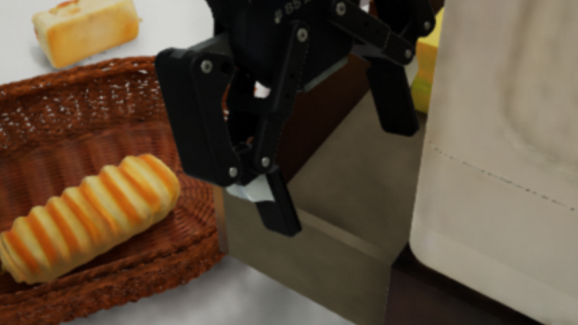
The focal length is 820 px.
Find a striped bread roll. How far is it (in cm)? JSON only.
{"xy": [117, 194], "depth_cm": 66.1}
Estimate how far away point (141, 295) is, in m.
0.636
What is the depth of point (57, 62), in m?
0.842
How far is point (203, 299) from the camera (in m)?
0.646
